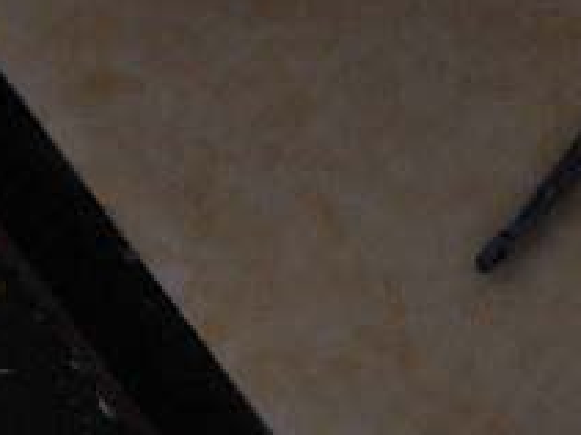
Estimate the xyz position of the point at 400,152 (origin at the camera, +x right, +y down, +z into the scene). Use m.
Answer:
(0.041, -0.024, 1.850)

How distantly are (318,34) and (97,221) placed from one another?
4.34 inches

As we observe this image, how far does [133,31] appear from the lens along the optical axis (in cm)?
187.0

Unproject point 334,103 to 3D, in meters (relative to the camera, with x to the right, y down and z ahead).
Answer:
(0.016, -0.043, 1.858)

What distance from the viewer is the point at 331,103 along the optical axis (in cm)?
185.8

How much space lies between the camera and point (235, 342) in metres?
1.82

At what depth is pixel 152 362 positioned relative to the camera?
71.85 inches

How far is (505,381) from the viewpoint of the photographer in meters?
1.82

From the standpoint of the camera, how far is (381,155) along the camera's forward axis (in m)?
1.85

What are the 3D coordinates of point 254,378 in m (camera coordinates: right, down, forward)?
(-0.013, 0.059, 1.820)

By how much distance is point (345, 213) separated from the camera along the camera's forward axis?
184.2 cm

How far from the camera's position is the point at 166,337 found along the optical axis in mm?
1828

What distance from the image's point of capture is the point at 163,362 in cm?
182.5
